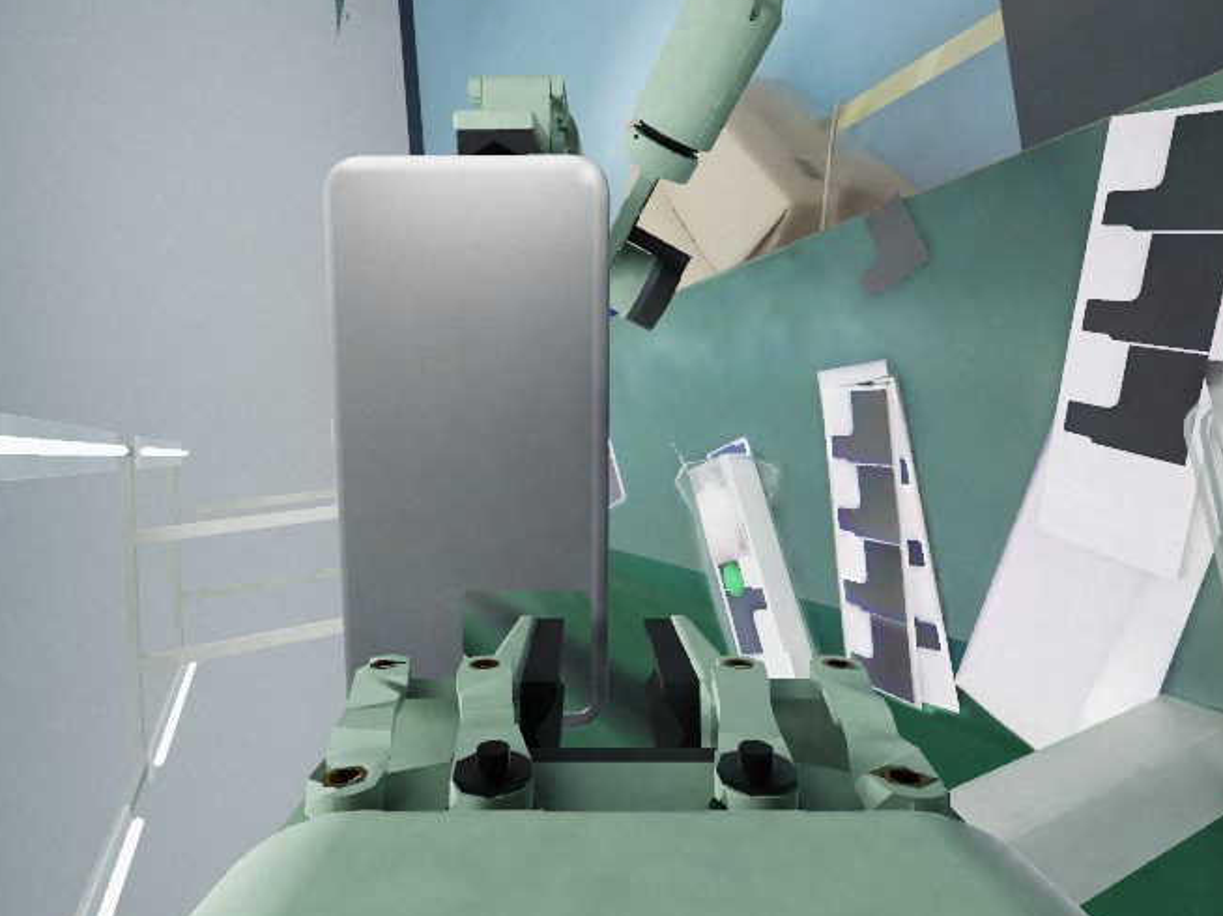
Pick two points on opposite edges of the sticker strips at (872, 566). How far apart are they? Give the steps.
Actual size ≈ 27.1 cm
Opposite edges: (856, 385), (884, 693)
Apparent size = √((884 − 856)² + (693 − 385)²) = 309 px
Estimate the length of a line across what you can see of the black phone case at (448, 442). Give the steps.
Actual size ≈ 8.0 cm
Opposite edges: (334, 442), (609, 442)
Apparent size = 609 − 334 = 275 px
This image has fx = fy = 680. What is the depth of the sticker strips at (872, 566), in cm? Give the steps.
Distance = focal length × actual size ÷ apparent size = 680 × 27.1 ÷ 309 = 59.6 cm
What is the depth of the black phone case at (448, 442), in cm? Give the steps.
Distance = focal length × actual size ÷ apparent size = 680 × 8.0 ÷ 275 = 19.8 cm
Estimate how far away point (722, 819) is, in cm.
7.3
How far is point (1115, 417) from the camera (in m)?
0.425
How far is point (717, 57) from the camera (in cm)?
43.1
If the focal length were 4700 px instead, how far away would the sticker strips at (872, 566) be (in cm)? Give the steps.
Distance = focal length × actual size ÷ apparent size = 4700 × 27.1 ÷ 309 = 412.2 cm
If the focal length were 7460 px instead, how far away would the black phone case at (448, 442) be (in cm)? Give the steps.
Distance = focal length × actual size ÷ apparent size = 7460 × 8.0 ÷ 275 = 217.0 cm
